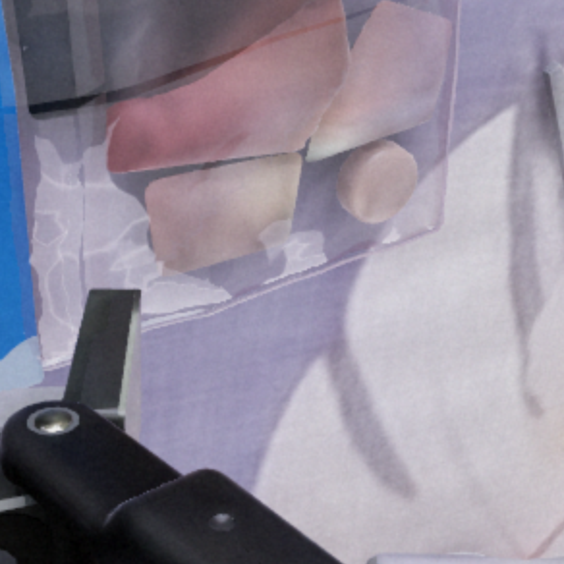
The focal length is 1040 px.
Q: How far back from the lens is the point at (225, 377)?
A: Around 26.9 cm
Q: Which is at less depth: the metal tweezers at (557, 76) or the point at (439, 420)?
A: The metal tweezers at (557, 76)
Q: Need the closer of the point at (464, 143) and the point at (445, 472) to the camera.
A: The point at (464, 143)
Q: How far does the camera sit from the point at (512, 157)?
A: Around 28.5 cm
Q: what is distance of the point at (10, 196) to the camera
A: Around 18.6 cm
Q: Determine the distance from the metal tweezers at (557, 76) to the point at (464, 143).
A: Around 2.9 cm
Q: depth from camera for the point at (360, 425)
A: Around 31.0 cm
Q: Not the pixel distance, the real one: how far is the point at (10, 196) from the point at (512, 157)?
A: Around 15.0 cm
